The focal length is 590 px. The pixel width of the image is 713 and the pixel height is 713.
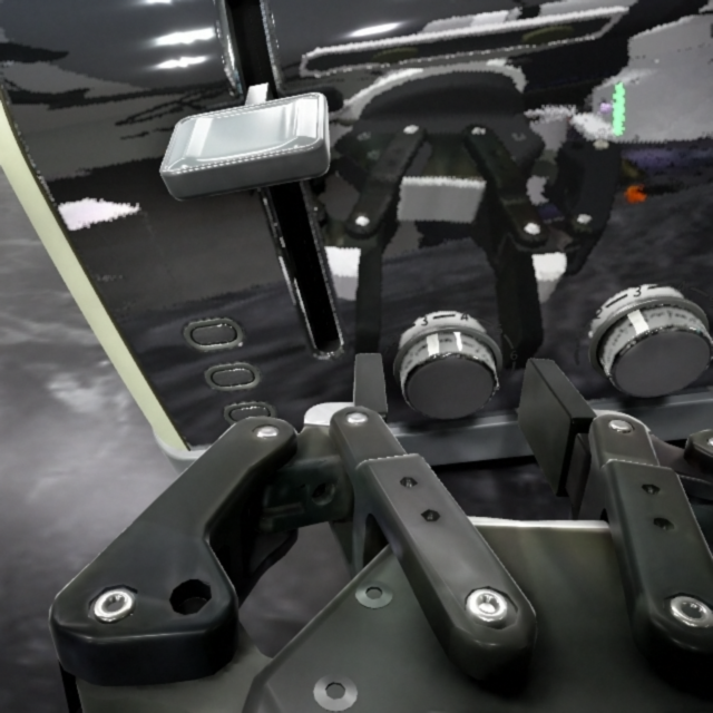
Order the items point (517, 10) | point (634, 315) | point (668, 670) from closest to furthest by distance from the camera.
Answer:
point (668, 670)
point (517, 10)
point (634, 315)

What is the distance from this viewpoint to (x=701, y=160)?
0.441 ft

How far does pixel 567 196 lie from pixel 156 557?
4.62 inches

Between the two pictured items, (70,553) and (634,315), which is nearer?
(634,315)

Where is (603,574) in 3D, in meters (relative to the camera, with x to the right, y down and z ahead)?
(0.037, 0.033, 0.089)

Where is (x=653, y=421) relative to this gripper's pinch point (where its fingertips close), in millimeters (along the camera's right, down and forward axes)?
(67, 13, 15)

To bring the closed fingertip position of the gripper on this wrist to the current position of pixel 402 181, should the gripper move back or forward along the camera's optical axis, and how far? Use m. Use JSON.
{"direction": "back", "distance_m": 0.034}

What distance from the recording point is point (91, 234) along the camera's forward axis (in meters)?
0.149

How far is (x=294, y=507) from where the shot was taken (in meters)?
0.124

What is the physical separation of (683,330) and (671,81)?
6.1cm

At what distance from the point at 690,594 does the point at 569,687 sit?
0.020 metres

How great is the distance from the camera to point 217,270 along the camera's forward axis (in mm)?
155

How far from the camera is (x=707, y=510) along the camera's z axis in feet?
0.395

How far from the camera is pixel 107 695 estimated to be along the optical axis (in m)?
0.075

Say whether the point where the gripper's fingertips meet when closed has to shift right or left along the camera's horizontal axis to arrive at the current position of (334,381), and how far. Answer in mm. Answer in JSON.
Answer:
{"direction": "left", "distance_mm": 34}

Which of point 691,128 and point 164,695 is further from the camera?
point 691,128

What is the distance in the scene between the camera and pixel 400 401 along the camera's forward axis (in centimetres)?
18.7

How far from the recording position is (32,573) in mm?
215

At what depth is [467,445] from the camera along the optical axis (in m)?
0.197

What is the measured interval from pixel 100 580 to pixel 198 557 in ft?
0.043

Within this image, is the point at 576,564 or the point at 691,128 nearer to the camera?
the point at 576,564

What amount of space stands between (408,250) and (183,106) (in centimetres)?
6.2

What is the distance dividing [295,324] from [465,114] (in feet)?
0.232

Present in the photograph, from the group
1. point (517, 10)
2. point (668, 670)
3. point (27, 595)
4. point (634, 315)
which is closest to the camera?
point (668, 670)

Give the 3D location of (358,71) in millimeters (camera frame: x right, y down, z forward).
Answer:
(0, -60, 125)

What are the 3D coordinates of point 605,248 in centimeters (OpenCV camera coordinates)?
(6.3, -2.7, 14.9)

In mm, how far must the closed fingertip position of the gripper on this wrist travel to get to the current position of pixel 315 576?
79
